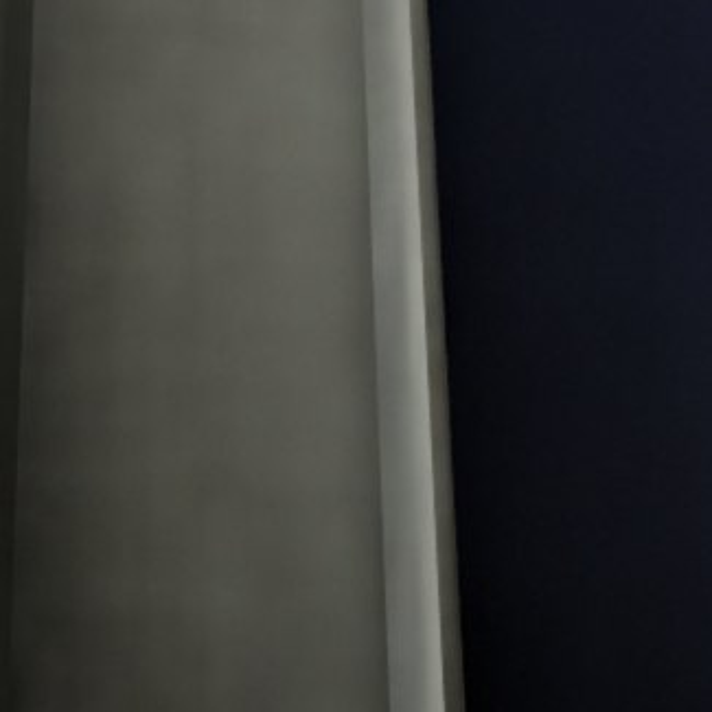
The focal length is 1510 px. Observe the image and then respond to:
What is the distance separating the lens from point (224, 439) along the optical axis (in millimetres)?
143

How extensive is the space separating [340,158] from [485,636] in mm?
48

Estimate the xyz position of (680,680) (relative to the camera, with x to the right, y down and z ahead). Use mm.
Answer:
(29, 29, 144)

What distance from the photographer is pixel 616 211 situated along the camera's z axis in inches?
6.06

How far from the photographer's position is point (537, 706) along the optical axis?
0.466 ft

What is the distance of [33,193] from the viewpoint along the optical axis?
14.6 cm

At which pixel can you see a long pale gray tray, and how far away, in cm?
[220,156], 14.9 cm

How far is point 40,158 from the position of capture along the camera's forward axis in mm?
147

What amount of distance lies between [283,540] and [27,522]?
0.078 ft

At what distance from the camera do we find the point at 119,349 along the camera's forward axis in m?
0.144

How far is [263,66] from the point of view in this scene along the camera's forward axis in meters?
0.152

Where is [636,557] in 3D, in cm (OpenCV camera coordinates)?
(2.6, 1.9, 14.6)

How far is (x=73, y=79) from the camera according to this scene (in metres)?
0.150

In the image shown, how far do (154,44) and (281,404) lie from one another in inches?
1.55
